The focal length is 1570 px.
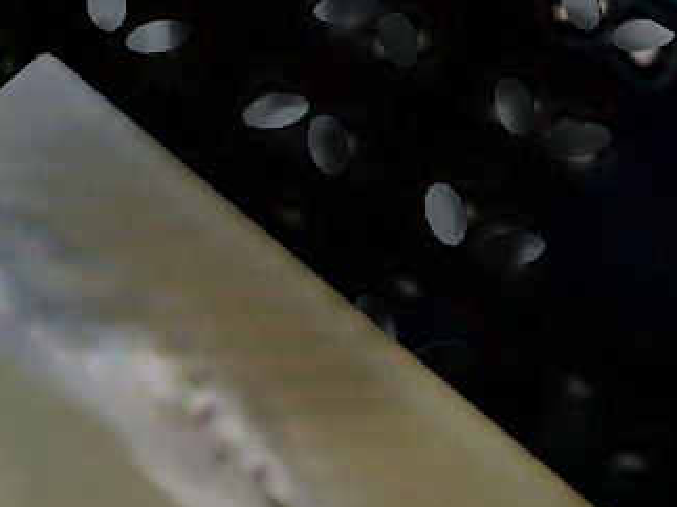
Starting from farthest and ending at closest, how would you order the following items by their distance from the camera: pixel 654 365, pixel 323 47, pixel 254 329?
pixel 323 47, pixel 654 365, pixel 254 329

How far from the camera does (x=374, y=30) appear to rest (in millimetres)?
483

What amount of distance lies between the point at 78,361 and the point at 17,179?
1.7cm

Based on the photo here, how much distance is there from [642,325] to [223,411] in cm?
33.8

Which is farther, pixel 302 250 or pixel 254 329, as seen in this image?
pixel 302 250

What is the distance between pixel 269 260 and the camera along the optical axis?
0.437 ft

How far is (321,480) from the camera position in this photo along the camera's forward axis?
127mm

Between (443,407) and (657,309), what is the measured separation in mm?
336

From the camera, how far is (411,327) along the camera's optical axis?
1.484 feet

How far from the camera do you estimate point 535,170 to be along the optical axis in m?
0.468

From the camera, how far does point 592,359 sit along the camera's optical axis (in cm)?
44.9

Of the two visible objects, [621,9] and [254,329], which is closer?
[254,329]

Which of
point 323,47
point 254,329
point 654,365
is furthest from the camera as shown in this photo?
point 323,47

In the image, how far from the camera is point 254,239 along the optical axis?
134mm

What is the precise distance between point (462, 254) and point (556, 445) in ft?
0.205

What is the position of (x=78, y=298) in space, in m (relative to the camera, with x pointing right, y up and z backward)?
(-0.022, -0.004, -0.132)

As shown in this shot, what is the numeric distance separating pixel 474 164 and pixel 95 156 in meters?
0.338

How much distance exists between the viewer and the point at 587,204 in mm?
465

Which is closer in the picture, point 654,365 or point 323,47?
point 654,365

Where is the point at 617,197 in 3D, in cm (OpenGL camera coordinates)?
(8.3, 1.7, -46.5)

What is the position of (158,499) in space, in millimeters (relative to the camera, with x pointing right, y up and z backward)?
(-15, -20, -127)

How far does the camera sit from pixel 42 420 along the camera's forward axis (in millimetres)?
129
